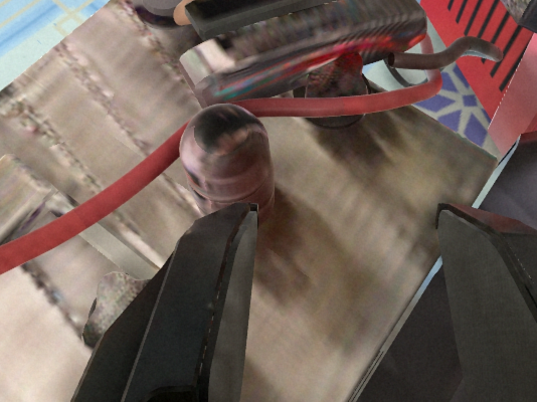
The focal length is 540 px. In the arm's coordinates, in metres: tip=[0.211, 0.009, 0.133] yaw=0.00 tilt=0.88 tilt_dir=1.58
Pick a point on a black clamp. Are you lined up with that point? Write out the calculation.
Black clamp: at (237, 26)
Spot straight below the gripper: (342, 256)
Error right in the image ≈ -0.030 m
Error up in the image ≈ 0.058 m
Image right, in the arm's axes = (cos(yaw), sin(yaw)) = (cos(0.00), sin(0.00)) = (1.000, 0.000)
Image up, in the arm's axes = (-sin(yaw), cos(yaw)) = (0.000, 1.000)
Move = error right × image right + error up × image up = -0.030 × (1.000, 0.000) + 0.058 × (0.000, 1.000) = (-0.030, 0.058) m
New position = tip + move = (0.211, 0.009) + (-0.030, 0.058) = (0.181, 0.067) m
Distance to move = √((-0.030)² + 0.058²) = 0.065 m
Lined up (within 0.02 m)? 0.065 ≥ 0.02, so no
